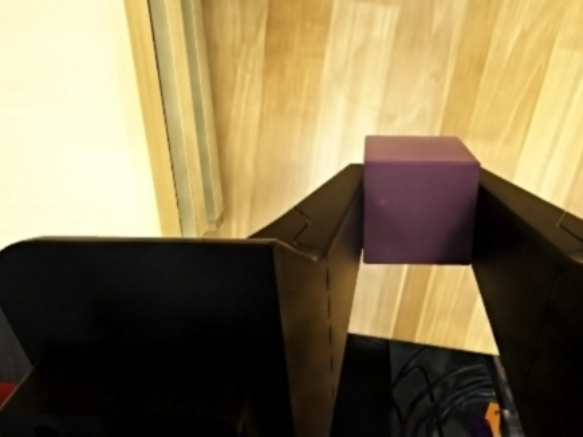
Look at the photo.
Operator: The spot at (551,160) or the spot at (441,213), farther from camera?
Robot: The spot at (551,160).
Operator: is the camera less than 4 cm away from the small purple cube seen at (420,169)
Write 1 for yes and 0 for no.
Robot: 0
Operator: Are the camera and the spot at (291,240) less than 3 cm apart? Write 1 for yes and 0 for no.
Robot: 0
Operator: how far apart the spot at (551,160) and the spot at (524,23)
[cm] Roughly is fine.
Robot: 6 cm.
Operator: Verify: the spot at (379,219) has smaller depth from the camera than the spot at (524,23). Write 1 for yes and 0 for no.
Robot: 1
